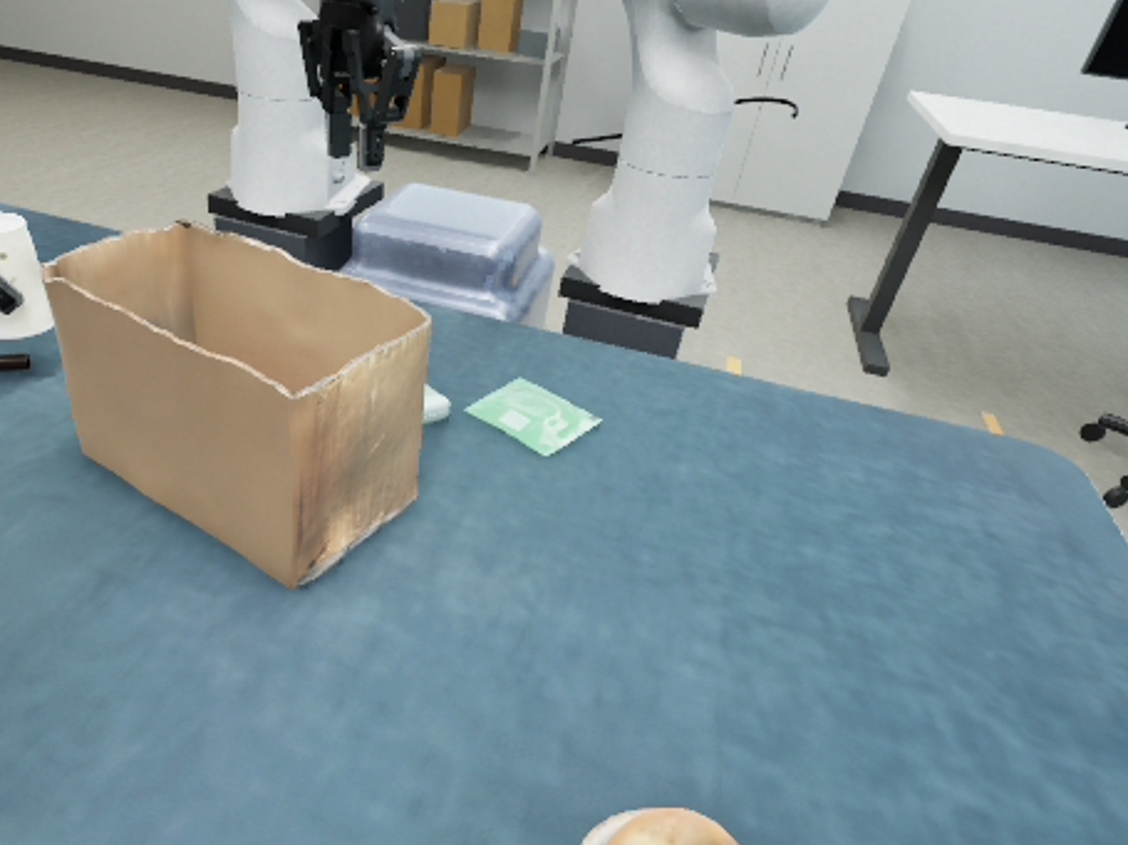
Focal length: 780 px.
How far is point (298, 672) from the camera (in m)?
0.464
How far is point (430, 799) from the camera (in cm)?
40.7
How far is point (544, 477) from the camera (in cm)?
64.5
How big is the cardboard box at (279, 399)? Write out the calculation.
True size ≈ 29.7 cm
Edge pixels: (59, 256), (416, 488)
Size in pixels = √((416 − 59)² + (488 − 256)²) = 426 px
